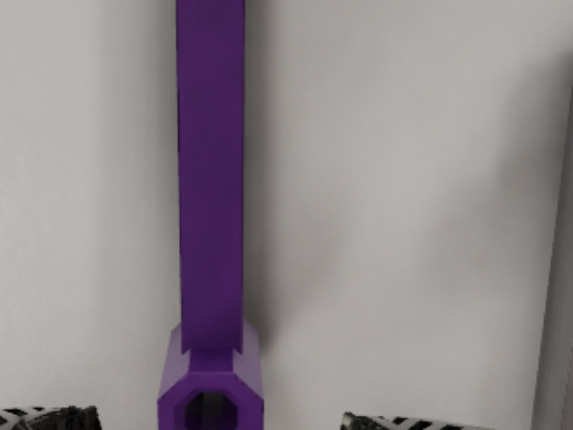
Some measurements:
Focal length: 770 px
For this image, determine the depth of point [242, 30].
9.0 cm
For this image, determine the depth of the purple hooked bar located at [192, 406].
10.0 cm
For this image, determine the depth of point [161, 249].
11.1 cm
